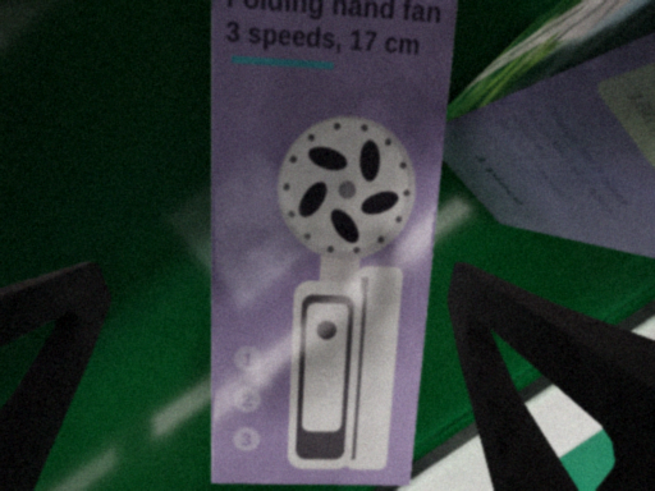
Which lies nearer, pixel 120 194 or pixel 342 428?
pixel 342 428

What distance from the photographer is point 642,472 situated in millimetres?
46

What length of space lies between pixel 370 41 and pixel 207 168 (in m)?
0.11

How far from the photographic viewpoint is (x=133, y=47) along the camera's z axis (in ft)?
0.60

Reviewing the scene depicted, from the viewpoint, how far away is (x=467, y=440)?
216 mm

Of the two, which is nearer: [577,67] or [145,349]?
[577,67]

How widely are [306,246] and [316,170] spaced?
0.03 m

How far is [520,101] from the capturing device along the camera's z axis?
10.4 cm

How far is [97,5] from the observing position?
0.586 feet

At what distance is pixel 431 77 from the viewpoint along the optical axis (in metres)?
0.13

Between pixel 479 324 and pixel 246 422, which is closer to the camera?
pixel 479 324

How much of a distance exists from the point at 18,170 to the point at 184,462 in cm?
18.0

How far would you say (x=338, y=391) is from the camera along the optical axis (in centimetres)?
14.4

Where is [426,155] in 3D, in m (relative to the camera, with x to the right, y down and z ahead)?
(0.034, -0.031, 0.131)

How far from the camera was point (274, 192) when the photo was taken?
0.13 m

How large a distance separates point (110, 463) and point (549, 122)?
269mm

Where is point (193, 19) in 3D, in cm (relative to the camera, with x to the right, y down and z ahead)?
(-6.4, -10.8, 18.1)

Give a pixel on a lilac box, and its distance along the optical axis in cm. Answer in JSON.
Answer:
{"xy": [335, 375], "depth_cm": 14.3}
